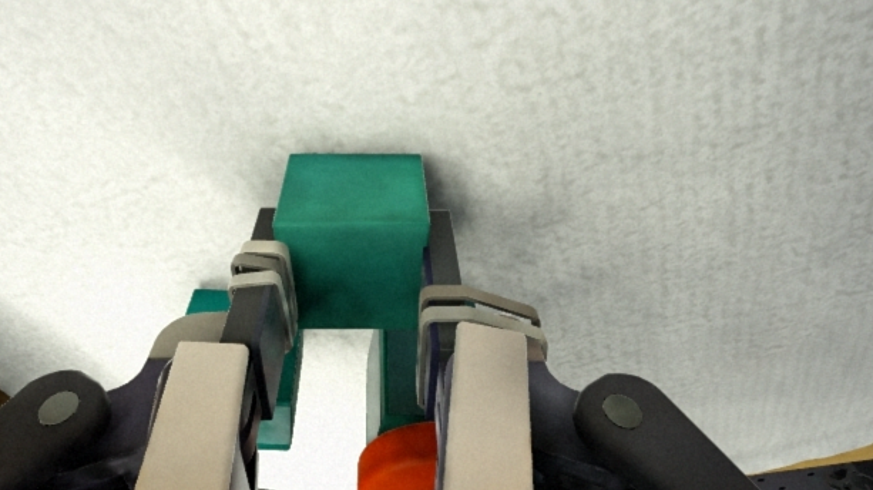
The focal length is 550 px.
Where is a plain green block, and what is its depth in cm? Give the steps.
Position in the image: (366, 275)
Edges: (351, 154), (351, 328)
Span in the image = 328 - 154 = 174 px
Physical span ~ 3.9 cm
Distance from the camera = focal length * physical span / span in the image = 550 * 3.9 / 174 = 12.3 cm
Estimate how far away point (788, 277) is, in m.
0.155
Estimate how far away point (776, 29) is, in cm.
11.2
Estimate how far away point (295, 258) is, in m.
0.111
